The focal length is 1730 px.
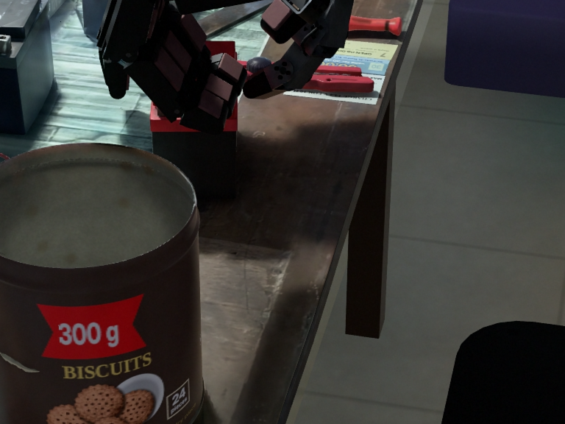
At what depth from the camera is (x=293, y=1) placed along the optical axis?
53.39 inches

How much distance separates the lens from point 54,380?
1.128 m

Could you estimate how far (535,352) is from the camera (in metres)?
1.820

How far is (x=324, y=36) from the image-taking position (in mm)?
1403

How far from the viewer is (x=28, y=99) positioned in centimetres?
152.2

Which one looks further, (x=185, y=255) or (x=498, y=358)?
(x=498, y=358)

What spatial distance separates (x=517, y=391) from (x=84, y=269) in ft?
2.602

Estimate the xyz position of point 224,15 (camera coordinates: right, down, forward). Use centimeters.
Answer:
(-5.7, -19.2, 169.8)

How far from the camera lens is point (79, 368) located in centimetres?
112.1

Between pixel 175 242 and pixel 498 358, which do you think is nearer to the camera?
pixel 175 242

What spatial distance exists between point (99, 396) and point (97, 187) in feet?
0.540

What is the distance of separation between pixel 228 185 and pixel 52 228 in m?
0.231

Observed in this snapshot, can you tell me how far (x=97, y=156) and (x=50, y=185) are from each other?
40 mm

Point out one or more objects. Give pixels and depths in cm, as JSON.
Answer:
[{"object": "red utility knife", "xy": [346, 79], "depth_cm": 158.0}, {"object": "red screwdriver", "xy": [393, 26], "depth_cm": 166.4}]

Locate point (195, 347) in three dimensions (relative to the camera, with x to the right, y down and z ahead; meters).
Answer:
(-0.059, 0.092, 1.181)

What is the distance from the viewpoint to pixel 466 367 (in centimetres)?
180.0

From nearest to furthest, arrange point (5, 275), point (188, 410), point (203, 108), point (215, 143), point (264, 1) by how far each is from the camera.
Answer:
point (5, 275)
point (188, 410)
point (203, 108)
point (215, 143)
point (264, 1)

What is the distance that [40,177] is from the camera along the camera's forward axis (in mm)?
1210
